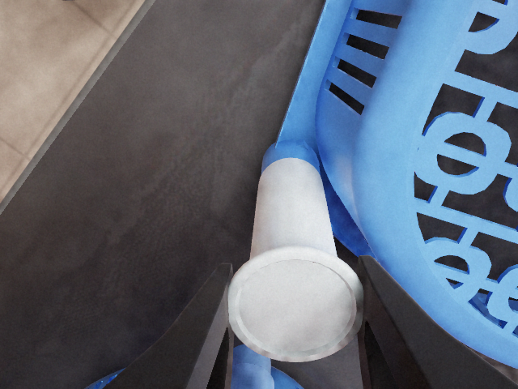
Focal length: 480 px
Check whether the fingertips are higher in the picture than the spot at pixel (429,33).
no
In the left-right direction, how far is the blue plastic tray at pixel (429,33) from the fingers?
2.9 cm to the right
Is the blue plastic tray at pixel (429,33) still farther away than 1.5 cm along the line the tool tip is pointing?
yes
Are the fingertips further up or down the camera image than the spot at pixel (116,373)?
up
